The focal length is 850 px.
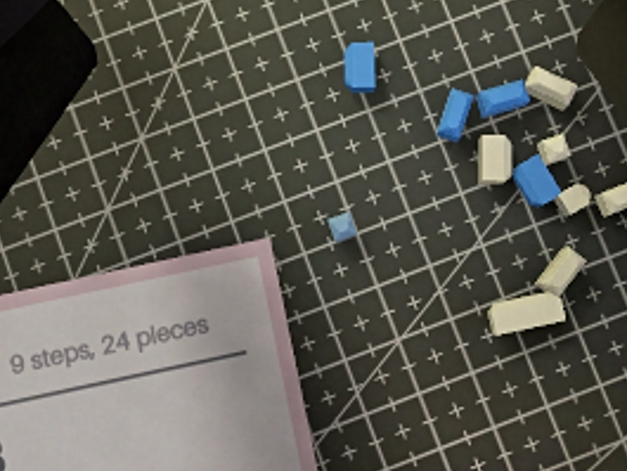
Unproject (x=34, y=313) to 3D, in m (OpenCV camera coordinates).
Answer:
(-0.049, 0.014, 0.151)

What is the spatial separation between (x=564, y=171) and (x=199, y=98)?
0.219ft

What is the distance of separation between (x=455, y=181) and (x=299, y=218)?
0.094 ft

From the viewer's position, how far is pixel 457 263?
150 mm

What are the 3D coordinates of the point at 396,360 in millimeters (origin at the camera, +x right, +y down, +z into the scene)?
(15, 22, 150)

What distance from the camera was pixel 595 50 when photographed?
113 mm

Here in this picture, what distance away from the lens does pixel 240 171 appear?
0.503 ft

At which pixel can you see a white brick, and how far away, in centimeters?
(550, 88), 14.7 centimeters

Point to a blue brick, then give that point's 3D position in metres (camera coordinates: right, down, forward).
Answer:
(535,181), at (0.039, -0.009, 0.147)

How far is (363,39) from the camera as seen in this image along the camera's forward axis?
154 mm

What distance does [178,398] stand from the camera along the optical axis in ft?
0.49

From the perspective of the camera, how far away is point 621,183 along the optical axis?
5.93 inches

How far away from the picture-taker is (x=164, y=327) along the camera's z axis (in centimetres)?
14.9

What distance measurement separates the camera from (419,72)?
15.3 centimetres

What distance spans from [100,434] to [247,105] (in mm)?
63

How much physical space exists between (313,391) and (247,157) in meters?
0.04
